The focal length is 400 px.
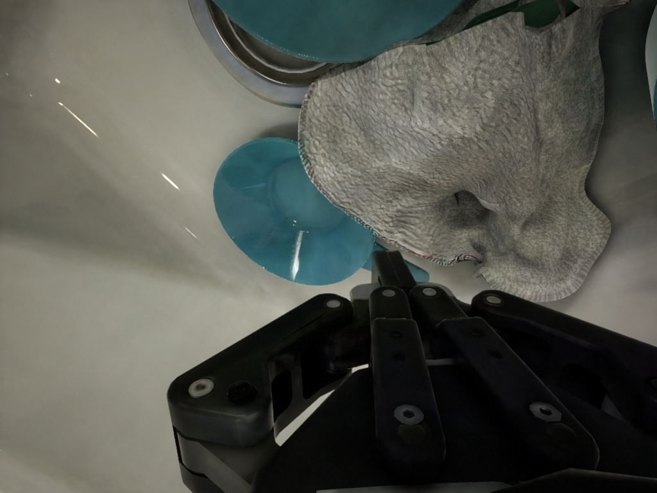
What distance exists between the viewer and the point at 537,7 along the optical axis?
0.158 metres

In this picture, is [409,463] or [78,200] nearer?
[409,463]

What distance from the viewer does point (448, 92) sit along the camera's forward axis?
151mm

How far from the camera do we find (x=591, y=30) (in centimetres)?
13.5

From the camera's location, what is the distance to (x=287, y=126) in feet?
0.782

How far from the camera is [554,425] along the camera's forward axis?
0.233ft

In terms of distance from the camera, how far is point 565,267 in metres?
0.201

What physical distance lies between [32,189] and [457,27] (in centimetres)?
25.0

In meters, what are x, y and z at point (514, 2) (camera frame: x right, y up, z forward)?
(0.063, 0.082, 0.135)

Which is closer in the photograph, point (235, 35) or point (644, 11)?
point (644, 11)

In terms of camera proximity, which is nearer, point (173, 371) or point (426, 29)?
point (426, 29)

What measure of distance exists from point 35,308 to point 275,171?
15.7cm

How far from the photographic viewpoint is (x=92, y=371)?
231mm

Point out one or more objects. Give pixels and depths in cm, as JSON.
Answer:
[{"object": "towel", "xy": [527, 131], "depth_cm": 15.3}, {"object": "sink strainer basket", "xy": [320, 64], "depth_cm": 21.2}]

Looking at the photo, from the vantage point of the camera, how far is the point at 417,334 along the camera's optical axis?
0.322 feet

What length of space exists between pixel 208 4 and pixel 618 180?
0.741 ft

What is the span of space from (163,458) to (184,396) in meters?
0.194

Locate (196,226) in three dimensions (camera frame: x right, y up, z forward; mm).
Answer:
(-97, 15, 295)
